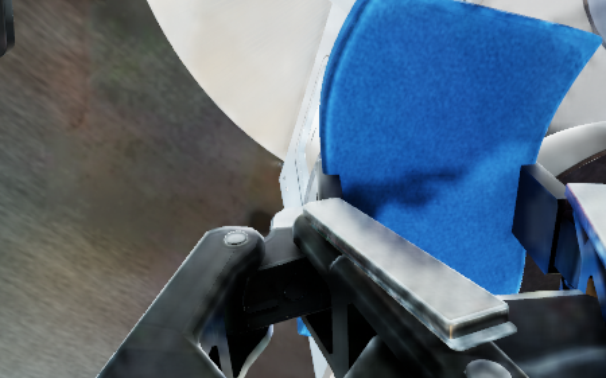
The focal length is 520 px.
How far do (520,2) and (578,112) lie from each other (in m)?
0.077

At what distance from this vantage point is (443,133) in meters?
0.140

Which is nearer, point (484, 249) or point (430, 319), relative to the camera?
point (430, 319)

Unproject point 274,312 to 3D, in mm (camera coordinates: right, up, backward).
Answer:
(-6, -27, -115)

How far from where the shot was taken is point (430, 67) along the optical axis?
132 millimetres

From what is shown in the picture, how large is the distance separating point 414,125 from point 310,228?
0.046 m

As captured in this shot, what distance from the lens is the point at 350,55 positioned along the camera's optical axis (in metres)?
0.131

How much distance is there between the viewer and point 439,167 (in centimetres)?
14.4

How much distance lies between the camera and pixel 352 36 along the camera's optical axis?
129 millimetres

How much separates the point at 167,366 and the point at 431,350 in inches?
1.52

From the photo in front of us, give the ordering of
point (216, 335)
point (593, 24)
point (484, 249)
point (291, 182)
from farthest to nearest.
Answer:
point (291, 182)
point (593, 24)
point (484, 249)
point (216, 335)

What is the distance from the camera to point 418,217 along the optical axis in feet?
0.496

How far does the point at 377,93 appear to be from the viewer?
13.5 centimetres

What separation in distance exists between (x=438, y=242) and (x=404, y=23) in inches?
2.59

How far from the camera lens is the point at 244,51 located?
0.694 m

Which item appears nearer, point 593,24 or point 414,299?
point 414,299

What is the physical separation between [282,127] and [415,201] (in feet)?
2.005

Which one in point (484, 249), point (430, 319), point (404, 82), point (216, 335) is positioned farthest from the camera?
point (484, 249)

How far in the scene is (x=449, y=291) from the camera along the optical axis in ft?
0.237

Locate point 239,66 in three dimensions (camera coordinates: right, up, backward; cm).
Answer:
(-8.7, 16.8, -70.2)

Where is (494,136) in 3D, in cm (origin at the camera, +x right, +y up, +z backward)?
(5.3, 1.5, -14.1)

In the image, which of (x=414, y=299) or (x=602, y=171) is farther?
(x=602, y=171)
